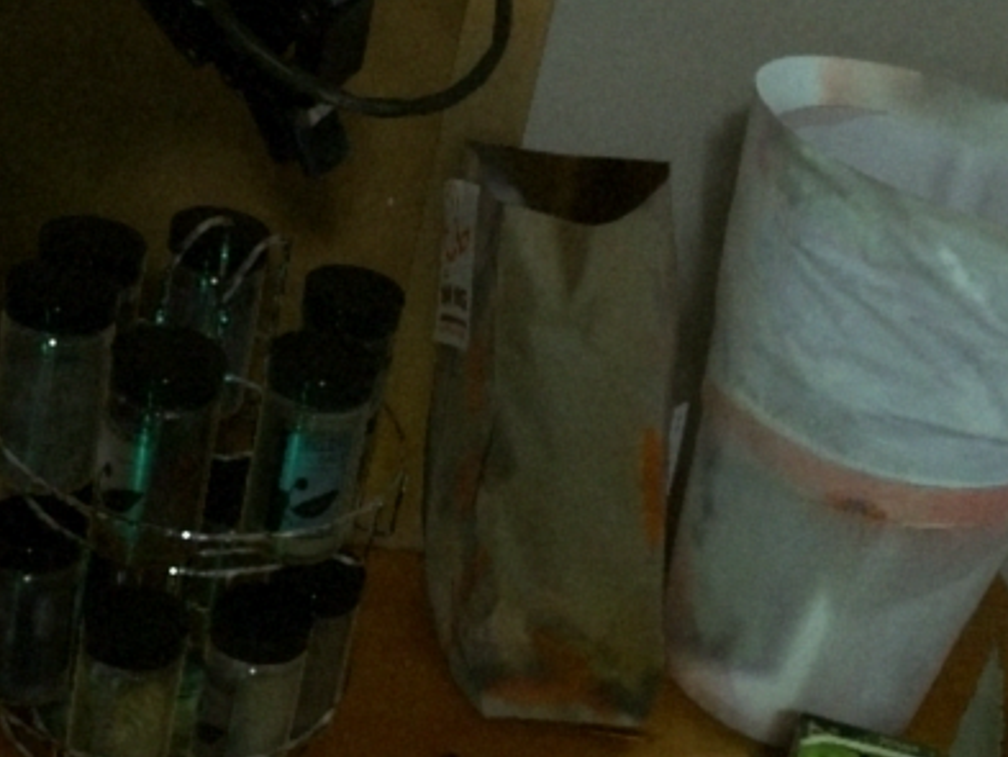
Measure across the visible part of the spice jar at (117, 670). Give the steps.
Actual span ≈ 4.2 cm
Edge pixels: (77, 664), (179, 681)
Apparent span = sqrt((179 - 77)^2 + (681 - 664)^2) = 103 px
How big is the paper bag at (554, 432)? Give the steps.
Actual span ≈ 29.5 cm
Edge pixels: (532, 717), (577, 154)
Apparent span = sqrt((577 - 532)^2 + (717 - 154)^2) = 565 px
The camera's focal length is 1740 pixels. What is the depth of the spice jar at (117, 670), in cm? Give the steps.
Distance from the camera = focal length * actual span / apparent span = 1740 * 4.2 / 103 = 71.0 cm
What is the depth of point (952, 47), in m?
1.074
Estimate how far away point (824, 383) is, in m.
0.826
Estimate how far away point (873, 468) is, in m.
0.841
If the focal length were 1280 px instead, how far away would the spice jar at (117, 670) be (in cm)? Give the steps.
Distance from the camera = focal length * actual span / apparent span = 1280 * 4.2 / 103 = 52.2 cm
